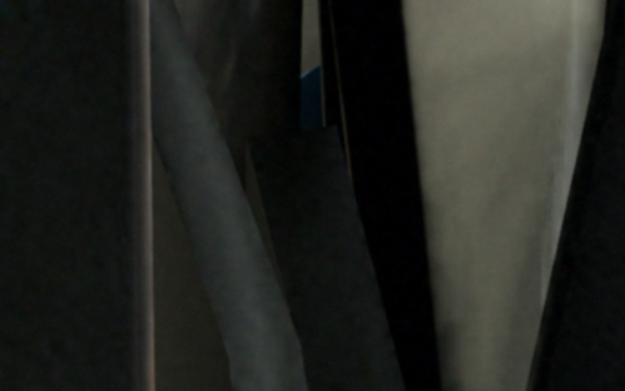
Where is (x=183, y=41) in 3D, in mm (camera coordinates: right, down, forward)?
(-14, -16, 485)

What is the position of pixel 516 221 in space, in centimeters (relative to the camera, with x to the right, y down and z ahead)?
(3.4, 0.4, 75.5)

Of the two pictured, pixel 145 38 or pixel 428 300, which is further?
pixel 428 300

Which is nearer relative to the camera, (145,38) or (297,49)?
(145,38)

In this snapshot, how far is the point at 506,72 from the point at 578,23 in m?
0.146

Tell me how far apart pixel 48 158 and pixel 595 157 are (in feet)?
0.327

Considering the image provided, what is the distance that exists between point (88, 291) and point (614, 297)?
0.095m

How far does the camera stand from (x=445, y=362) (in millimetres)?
647

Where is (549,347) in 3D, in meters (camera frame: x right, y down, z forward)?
(0.027, 0.017, 0.513)

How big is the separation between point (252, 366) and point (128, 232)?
18mm

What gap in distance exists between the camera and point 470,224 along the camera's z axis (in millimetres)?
679

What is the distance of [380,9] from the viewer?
0.588 metres

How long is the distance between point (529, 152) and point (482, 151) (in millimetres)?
80

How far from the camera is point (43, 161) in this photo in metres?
0.452

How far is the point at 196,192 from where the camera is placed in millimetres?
466

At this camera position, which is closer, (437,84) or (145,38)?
(145,38)

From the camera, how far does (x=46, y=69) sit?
1.514ft

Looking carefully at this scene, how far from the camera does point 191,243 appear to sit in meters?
0.461

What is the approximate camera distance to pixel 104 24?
18.35 inches

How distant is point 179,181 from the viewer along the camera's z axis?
46.8 centimetres
